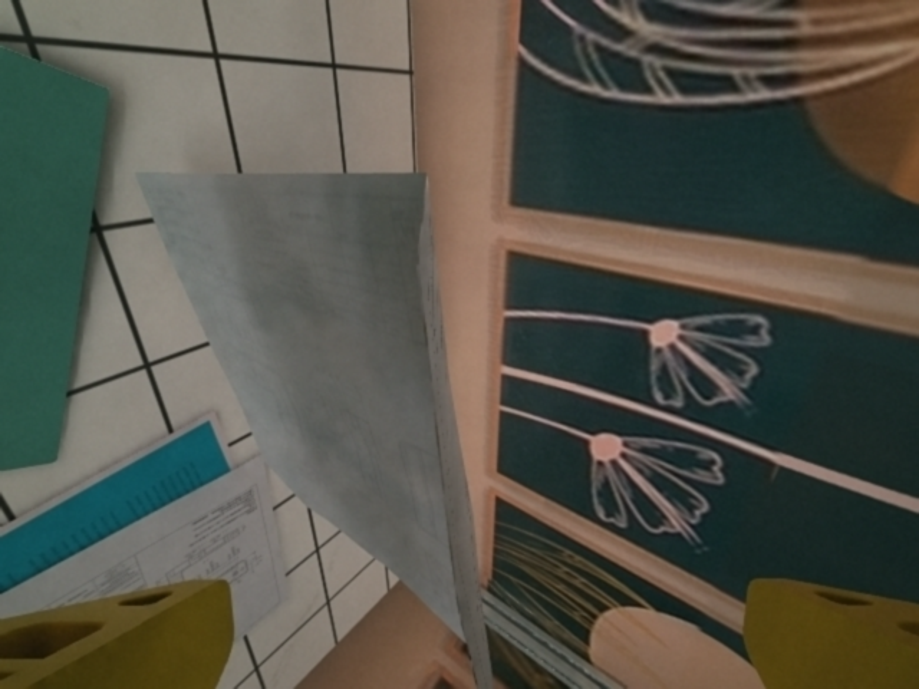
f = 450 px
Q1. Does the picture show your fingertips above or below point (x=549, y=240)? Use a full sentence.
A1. The fingertips appear below point (x=549, y=240) in the picture.

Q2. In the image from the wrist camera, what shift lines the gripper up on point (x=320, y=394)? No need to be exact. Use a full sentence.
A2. The sideways and vertical offset from the gripper's axis to point (x=320, y=394) is 7 cm to the left and 1 cm up.

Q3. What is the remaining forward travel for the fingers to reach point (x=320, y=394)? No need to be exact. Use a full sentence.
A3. The remaining forward travel before the fingers are even with point (x=320, y=394) is 12 cm.

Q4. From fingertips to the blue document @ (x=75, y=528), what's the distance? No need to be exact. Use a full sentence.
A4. The gap from the gripper tips to the blue document is around 38 cm.

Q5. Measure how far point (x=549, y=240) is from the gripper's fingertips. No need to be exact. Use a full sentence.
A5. The separation between the fingertips and point (x=549, y=240) measures 39 cm.

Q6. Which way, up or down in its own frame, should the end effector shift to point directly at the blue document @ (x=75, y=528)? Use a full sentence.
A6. In the gripper's own frame, pointing straight at the blue document @ (x=75, y=528) requires the gripper to move down.

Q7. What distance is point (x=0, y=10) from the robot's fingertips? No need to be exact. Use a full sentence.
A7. The Euclidean distance from the gripper fingertips to point (x=0, y=10) is 36 cm.

